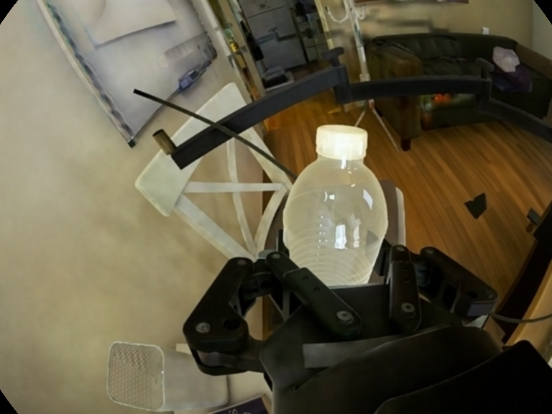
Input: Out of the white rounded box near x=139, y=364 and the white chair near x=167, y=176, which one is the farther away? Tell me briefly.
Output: The farther one is the white chair.
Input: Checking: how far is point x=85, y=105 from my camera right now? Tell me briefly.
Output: The camera is 14.0 inches from point x=85, y=105.
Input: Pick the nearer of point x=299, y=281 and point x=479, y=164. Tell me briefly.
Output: Point x=299, y=281 is closest.
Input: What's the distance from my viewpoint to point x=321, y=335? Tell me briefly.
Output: Maybe 2.7 inches.
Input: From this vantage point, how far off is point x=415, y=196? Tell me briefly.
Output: 46.6 inches from the camera.
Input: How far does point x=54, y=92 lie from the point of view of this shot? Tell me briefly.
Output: It's about 10.5 inches away.
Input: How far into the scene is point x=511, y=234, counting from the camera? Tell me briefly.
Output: About 30.4 inches.
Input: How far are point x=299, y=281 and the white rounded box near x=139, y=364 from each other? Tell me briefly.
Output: My estimate is 12.5 inches.
